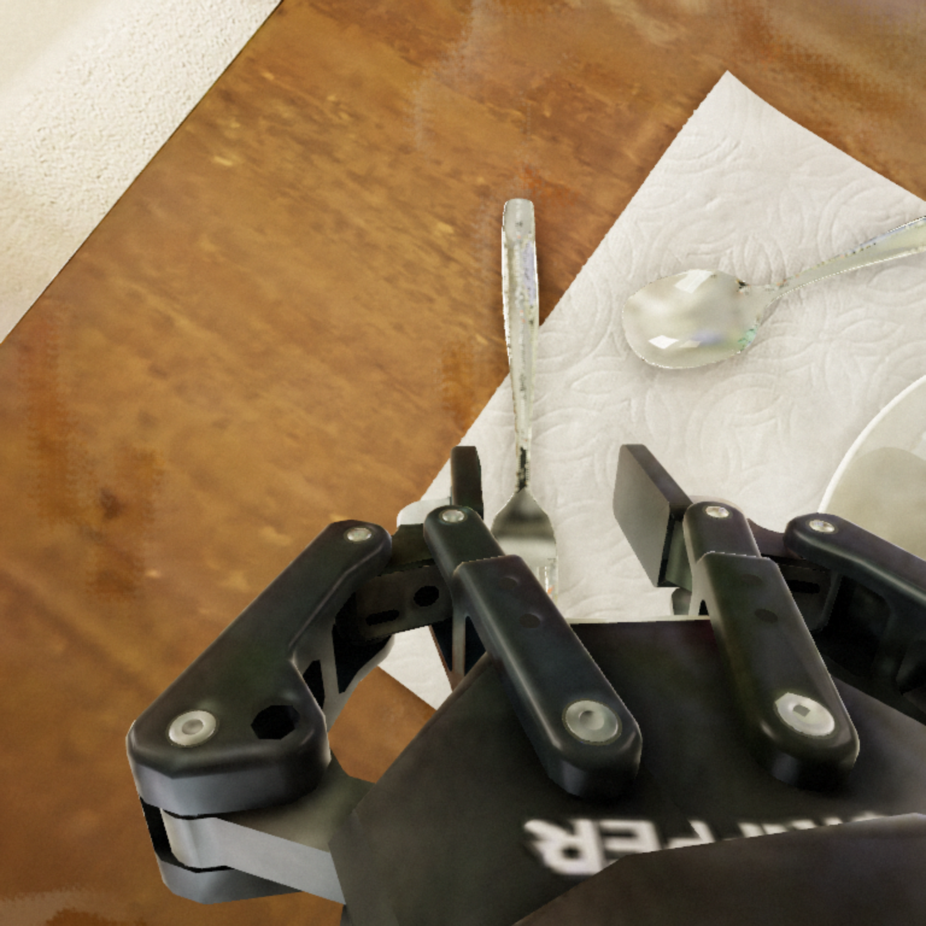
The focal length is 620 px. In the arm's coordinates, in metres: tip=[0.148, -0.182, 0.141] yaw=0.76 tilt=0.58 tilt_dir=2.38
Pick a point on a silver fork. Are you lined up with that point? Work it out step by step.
Silver fork: at (511, 528)
Going straight down, the gripper lands at: (520, 497)
Gap right in the picture ≈ -0.003 m
Gap up in the picture ≈ -0.012 m
Picture right, in the arm's axes = (cos(yaw), sin(yaw)) = (cos(0.76), sin(0.76)) = (0.725, 0.689)
Picture up, in the arm's axes = (-sin(yaw), cos(yaw)) = (-0.689, 0.725)
Move = gap right × picture right + gap up × picture up = -0.003 × (0.725, 0.689) + (-0.012) × (-0.689, 0.725) = (0.006, -0.011) m
Target = tip + move = (0.148, -0.182) + (0.006, -0.011) = (0.154, -0.193) m
Distance to move = √(0.006² + (-0.011)²) = 0.013 m
Lined up (within 0.02 m)? 0.013 < 0.02, so yes
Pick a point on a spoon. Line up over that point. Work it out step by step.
Spoon: at (669, 333)
Going straight down, the gripper lands at: (520, 497)
Gap right in the picture ≈ 0.061 m
Gap up in the picture ≈ 0.063 m
Picture right, in the arm's axes = (cos(yaw), sin(yaw)) = (cos(0.76), sin(0.76)) = (0.725, 0.689)
Picture up, in the arm's axes = (-sin(yaw), cos(yaw)) = (-0.689, 0.725)
Move = gap right × picture right + gap up × picture up = 0.061 × (0.725, 0.689) + 0.063 × (-0.689, 0.725) = (0.001, 0.088) m
Target = tip + move = (0.148, -0.182) + (0.001, 0.088) = (0.149, -0.094) m
Distance to move = √(0.001² + 0.088²) = 0.088 m
Lined up already (within 0.02 m)? 0.088 ≥ 0.02, so no
